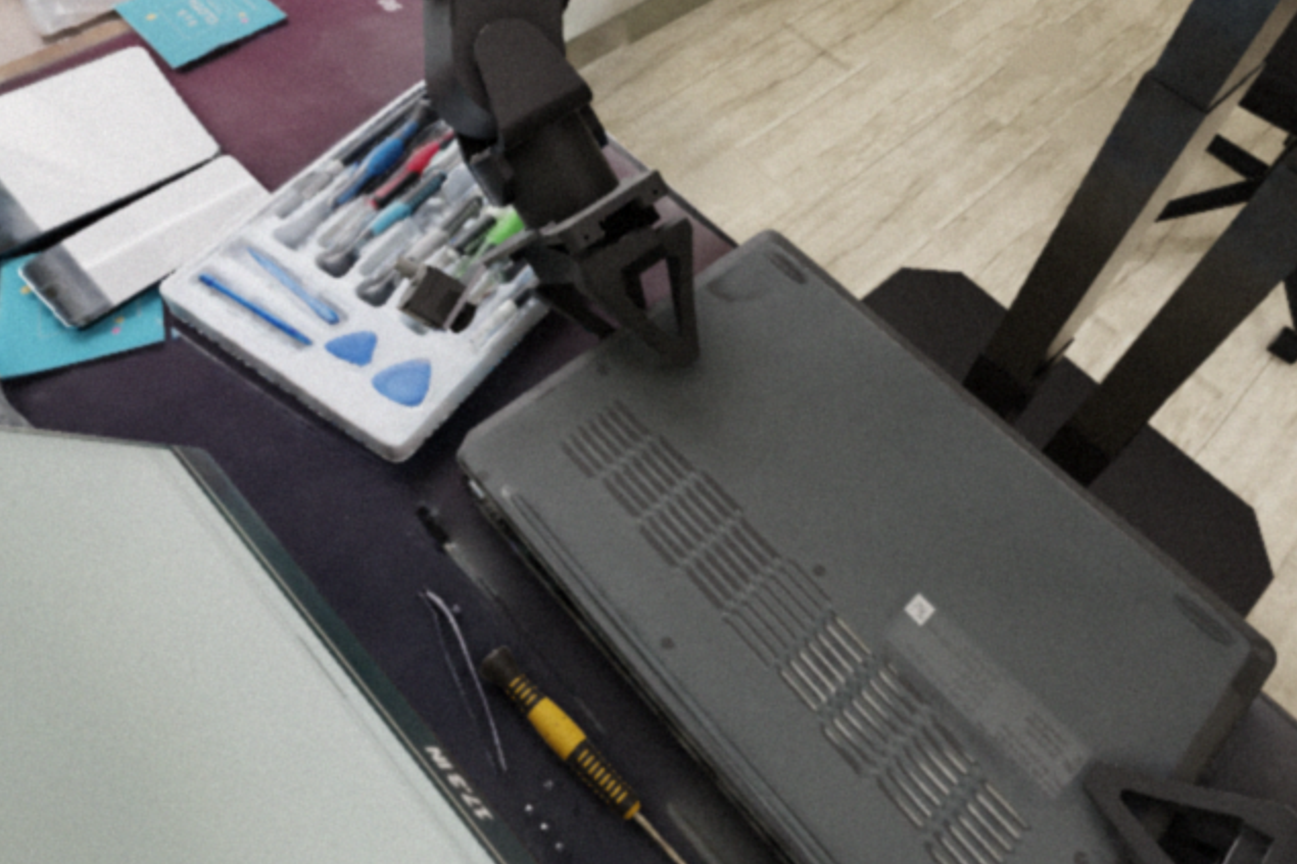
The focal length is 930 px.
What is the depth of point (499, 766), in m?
0.456
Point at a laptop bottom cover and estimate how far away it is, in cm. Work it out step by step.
Position in the image: (901, 607)
Edge pixels: (712, 767), (1060, 469)
Size in the image = sqrt((1060 - 712)^2 + (767 - 469)^2) = 458 px
True size ≈ 23.5 cm
Distance = focal length * true size / size in the image = 930 * 23.5 / 458 = 47.7 cm
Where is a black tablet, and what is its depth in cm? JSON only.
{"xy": [19, 184], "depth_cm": 60.6}
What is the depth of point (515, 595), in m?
0.502
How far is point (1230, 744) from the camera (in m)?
0.498
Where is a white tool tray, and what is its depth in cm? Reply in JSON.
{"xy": [309, 231], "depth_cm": 60.9}
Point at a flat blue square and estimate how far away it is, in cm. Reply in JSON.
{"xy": [186, 33], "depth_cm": 70.4}
